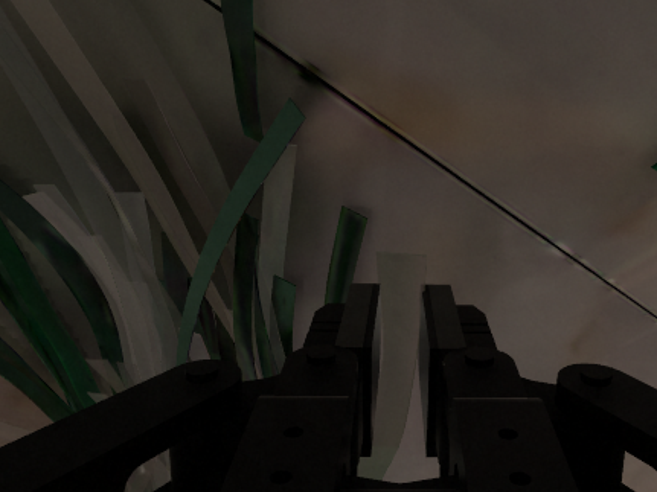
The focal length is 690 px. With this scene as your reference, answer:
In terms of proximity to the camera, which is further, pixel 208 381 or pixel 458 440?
pixel 208 381

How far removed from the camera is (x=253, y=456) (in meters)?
0.082

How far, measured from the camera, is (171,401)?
4.15 inches

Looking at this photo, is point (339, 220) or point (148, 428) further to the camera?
point (339, 220)

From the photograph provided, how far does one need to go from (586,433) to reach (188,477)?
62mm

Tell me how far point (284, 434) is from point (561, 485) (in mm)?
34

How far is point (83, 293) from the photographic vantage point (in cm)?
28.8

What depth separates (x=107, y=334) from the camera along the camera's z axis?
1.025 feet

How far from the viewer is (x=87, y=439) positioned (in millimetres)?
97

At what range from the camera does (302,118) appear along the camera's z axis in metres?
0.199

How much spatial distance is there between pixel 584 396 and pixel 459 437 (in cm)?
2.8

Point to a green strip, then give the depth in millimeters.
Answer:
(252, 180), 219 millimeters

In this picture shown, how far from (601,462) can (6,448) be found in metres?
0.084

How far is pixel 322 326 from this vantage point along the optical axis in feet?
0.468

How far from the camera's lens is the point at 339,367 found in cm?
11.4

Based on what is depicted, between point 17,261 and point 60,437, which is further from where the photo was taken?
point 17,261

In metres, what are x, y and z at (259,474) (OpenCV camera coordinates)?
(-0.007, 0.025, 0.079)

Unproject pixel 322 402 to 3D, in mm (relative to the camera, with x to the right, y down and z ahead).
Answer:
(-1, 21, 93)
